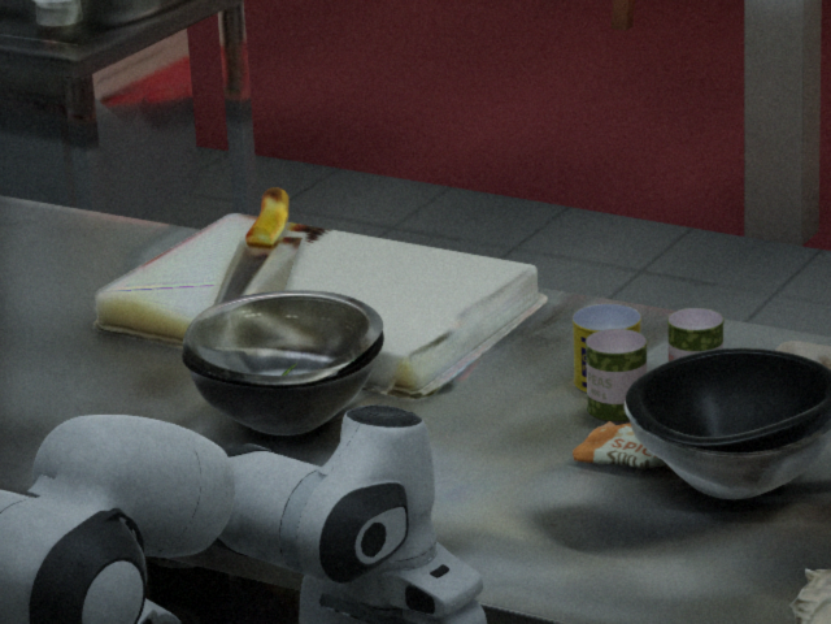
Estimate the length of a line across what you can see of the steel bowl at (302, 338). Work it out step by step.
True size ≈ 22.4 cm
Opposite edges: (183, 338), (377, 338)
Apparent size = 377 − 183 = 194 px
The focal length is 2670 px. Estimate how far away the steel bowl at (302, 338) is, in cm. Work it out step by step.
Depth = focal length × true size ÷ apparent size = 2670 × 22.4 ÷ 194 = 308.3 cm
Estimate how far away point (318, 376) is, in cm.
289.9
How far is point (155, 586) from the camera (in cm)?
318.2
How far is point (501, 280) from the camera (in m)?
3.250
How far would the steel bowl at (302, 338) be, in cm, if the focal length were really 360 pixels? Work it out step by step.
Depth = focal length × true size ÷ apparent size = 360 × 22.4 ÷ 194 = 41.6 cm
